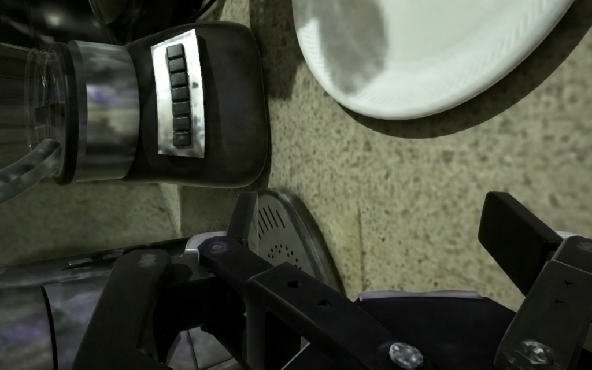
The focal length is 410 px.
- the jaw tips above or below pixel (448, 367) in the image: above
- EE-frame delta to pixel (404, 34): 0.05 m to the right, then 0.06 m up, then 0.14 m forward
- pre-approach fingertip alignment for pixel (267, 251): 0.05 m to the left, then 0.14 m down
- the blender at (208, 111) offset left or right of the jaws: 0.10 m to the left
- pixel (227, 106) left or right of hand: left
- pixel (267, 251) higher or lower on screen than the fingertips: lower
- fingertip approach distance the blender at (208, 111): 0.22 m
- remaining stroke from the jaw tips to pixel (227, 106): 0.23 m
